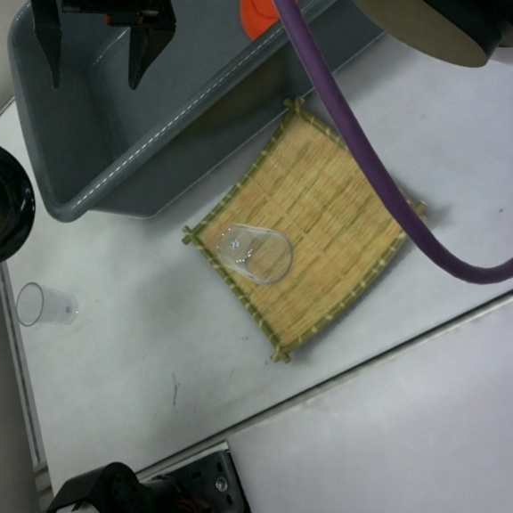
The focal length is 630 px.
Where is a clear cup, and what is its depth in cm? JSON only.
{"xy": [252, 246], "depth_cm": 66.1}
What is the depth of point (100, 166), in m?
0.898
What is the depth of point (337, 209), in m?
0.685
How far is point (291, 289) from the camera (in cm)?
70.4
